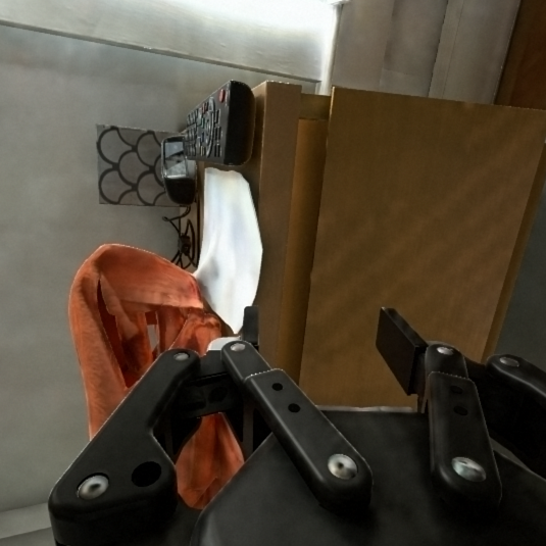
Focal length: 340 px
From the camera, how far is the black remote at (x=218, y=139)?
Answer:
20.9 cm.
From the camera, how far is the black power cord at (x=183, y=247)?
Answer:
50.3 cm.
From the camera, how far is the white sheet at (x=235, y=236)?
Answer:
26.4 cm.
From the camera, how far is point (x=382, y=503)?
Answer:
6.9 cm.
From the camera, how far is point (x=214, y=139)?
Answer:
21.7 cm.
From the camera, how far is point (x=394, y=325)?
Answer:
14.8 cm.
